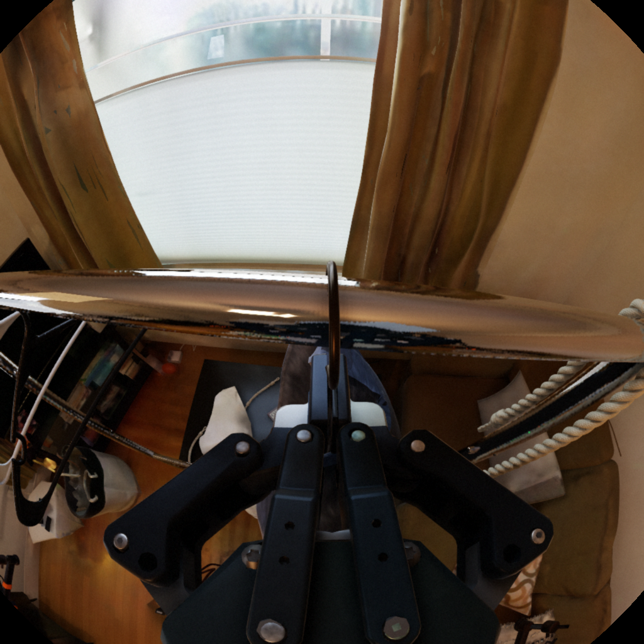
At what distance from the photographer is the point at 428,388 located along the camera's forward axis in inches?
52.42

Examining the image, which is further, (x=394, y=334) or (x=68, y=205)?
(x=68, y=205)

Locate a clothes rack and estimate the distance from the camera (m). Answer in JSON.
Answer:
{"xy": [386, 314], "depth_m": 0.079}

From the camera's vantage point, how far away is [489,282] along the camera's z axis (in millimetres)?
1336

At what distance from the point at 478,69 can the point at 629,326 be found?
0.815 meters

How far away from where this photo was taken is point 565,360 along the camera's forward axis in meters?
0.084

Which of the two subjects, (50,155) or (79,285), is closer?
(79,285)

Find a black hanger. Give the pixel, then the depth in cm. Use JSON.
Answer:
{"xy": [30, 358], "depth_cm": 17.9}

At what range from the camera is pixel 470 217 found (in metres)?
0.755

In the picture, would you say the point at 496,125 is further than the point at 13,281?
Yes

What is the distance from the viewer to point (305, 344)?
8.7 cm

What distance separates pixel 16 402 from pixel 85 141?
3.568 feet

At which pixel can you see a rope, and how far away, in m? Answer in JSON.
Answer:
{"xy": [576, 430], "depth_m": 0.126}

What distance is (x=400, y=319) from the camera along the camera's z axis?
0.079m

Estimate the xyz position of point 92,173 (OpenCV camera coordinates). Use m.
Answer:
(-0.906, -0.585, 0.780)

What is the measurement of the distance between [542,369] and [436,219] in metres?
0.961

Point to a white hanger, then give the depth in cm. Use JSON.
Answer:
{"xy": [72, 341], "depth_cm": 32.7}

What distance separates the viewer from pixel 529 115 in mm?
525

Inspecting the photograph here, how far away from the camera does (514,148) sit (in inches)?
24.73

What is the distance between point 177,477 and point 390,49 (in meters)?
0.860

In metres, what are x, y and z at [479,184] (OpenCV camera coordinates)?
(0.447, -0.390, 0.672)
